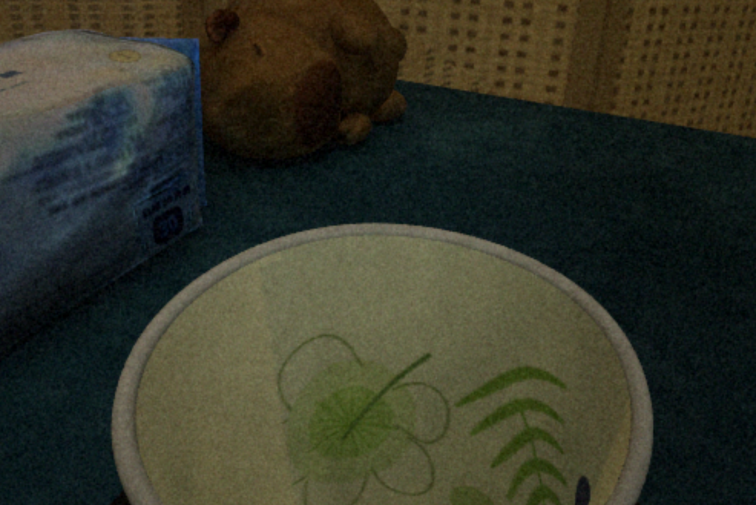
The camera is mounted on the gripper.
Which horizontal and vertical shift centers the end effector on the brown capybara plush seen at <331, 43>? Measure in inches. left by 2 inches, up by 6 inches
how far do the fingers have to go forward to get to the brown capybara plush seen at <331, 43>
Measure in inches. 15 inches
